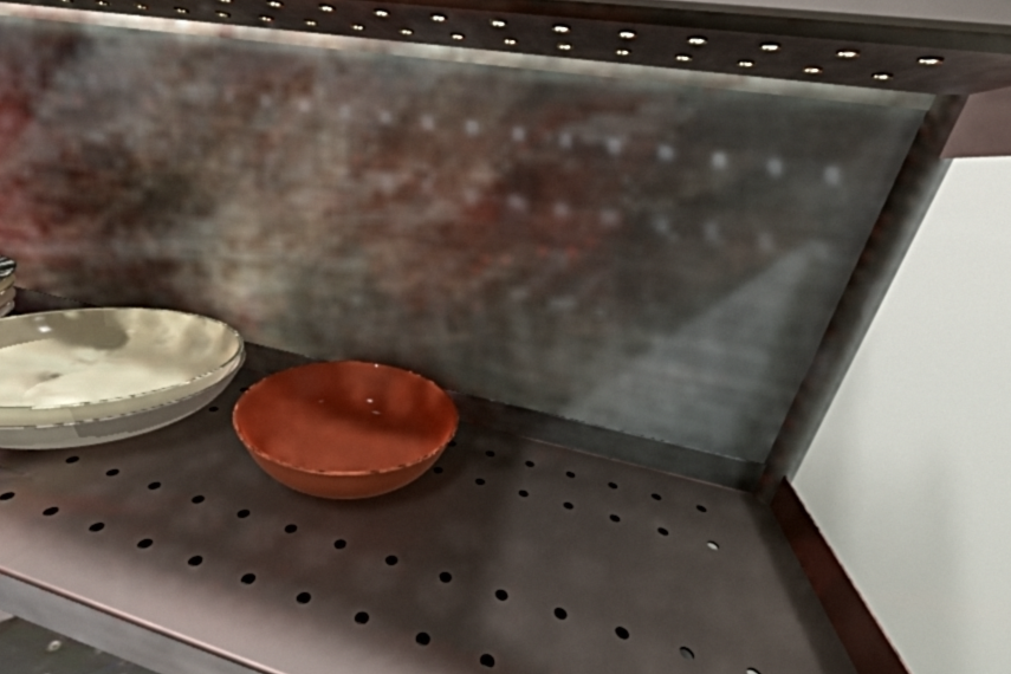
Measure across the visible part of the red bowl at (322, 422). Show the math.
Actual size ≈ 16.0 cm
Edges: (235, 429), (456, 429)
Size in the image = 456 − 235 = 221 px
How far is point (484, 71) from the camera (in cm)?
36.4
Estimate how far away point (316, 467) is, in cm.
37.0
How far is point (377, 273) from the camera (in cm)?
44.5
